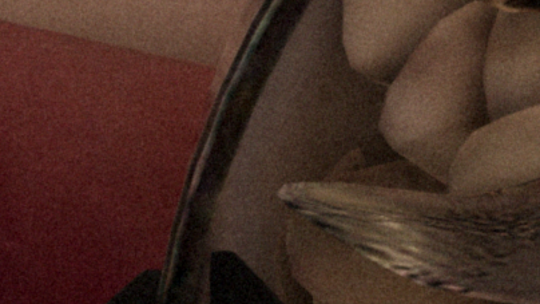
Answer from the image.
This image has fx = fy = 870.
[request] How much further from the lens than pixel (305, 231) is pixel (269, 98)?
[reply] 2.4 centimetres
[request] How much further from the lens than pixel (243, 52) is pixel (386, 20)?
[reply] 3.2 centimetres
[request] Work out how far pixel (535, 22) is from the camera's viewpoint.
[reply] 9.6 centimetres
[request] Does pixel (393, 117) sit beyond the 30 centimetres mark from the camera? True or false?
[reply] false
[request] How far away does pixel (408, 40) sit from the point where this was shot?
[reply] 11.0 centimetres
